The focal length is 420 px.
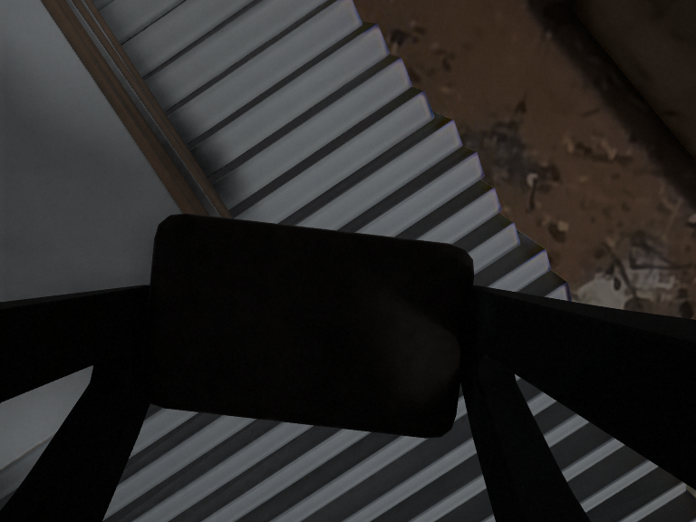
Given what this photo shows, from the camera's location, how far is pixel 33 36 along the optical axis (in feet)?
0.385

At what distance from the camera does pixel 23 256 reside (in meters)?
0.119

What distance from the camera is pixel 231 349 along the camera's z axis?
70 mm

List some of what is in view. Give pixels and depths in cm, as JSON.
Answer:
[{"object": "dark grey sanding block", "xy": [315, 340], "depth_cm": 7.0}, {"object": "white board", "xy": [156, 123], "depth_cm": 14.6}]

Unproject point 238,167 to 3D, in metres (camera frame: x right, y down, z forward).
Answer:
(-0.046, -0.040, 0.176)

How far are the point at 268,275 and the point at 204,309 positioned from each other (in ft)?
0.040

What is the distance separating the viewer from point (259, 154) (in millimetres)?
176

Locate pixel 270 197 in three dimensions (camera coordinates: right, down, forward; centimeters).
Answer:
(-3.3, -2.7, 17.7)

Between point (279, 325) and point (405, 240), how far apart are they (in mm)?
25

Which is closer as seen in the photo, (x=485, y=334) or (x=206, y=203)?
(x=485, y=334)

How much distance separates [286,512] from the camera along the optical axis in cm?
18.1

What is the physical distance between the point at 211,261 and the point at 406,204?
121mm

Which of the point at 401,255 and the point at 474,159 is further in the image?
the point at 474,159

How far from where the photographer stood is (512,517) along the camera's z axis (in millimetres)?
55

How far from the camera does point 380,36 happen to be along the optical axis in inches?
6.97

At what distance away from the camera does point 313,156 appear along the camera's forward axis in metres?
0.182

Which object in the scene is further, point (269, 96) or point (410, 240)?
point (269, 96)
